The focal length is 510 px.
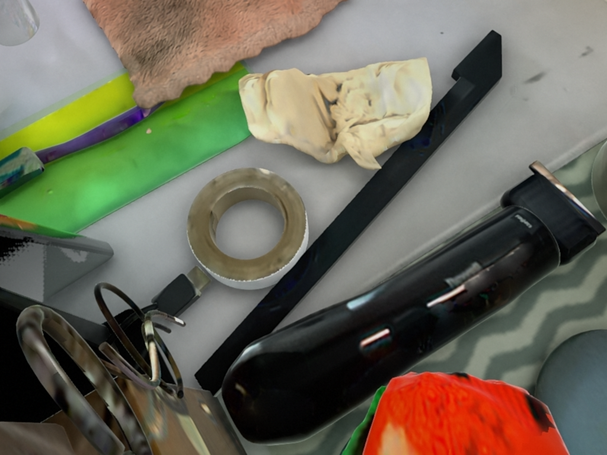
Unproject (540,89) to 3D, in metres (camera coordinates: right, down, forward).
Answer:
(0.126, -0.073, 0.274)

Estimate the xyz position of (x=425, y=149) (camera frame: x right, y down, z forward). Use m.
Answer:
(0.061, -0.039, 0.256)

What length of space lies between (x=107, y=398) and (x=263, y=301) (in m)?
0.127

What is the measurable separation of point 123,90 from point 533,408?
0.816 ft

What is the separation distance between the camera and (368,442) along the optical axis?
151 mm

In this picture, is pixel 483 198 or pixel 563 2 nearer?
pixel 483 198

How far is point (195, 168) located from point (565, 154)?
18.8 cm

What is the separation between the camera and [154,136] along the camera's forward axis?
0.273 metres

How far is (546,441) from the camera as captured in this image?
15.3 cm

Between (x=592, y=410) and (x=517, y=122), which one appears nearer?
(x=592, y=410)

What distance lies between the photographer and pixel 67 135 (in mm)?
276

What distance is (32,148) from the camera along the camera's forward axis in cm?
27.4

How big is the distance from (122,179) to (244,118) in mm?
71

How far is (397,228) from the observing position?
0.823 feet

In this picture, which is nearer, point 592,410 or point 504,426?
point 504,426

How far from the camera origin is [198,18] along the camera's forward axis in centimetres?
28.7

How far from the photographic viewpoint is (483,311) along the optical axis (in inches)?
8.34

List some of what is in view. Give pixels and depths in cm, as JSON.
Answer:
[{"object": "long black bar", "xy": [299, 282], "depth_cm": 23.6}, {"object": "toothbrush", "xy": [12, 164], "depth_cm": 25.5}, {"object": "crumpled cream tissue", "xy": [277, 104], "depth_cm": 24.5}, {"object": "tape roll", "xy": [228, 191], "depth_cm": 24.3}, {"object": "black hair clipper", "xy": [345, 356], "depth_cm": 19.9}]
